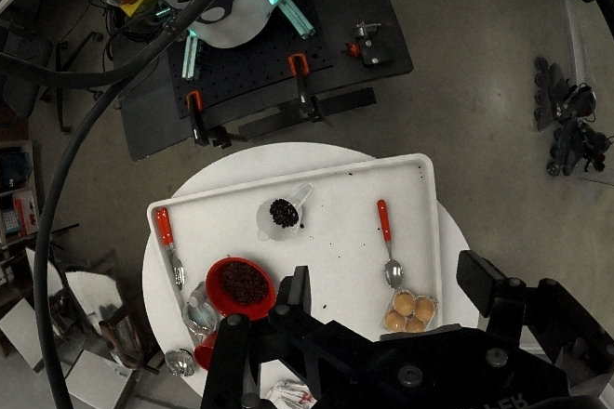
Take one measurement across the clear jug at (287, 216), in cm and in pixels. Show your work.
Real size ≈ 7.9 cm
Edges: (279, 196), (295, 234)
Size in the image = √((295 - 279)² + (234 - 196)²) = 41 px
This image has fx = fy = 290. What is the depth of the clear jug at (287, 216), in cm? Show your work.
Distance from the camera = focal length × real size / size in the image = 290 × 7.9 / 41 = 55.9 cm
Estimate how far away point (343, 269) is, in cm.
62.6
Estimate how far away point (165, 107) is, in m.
0.499
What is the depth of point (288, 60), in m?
0.452
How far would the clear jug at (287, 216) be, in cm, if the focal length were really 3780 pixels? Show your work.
Distance from the camera = focal length × real size / size in the image = 3780 × 7.9 / 41 = 728.3 cm
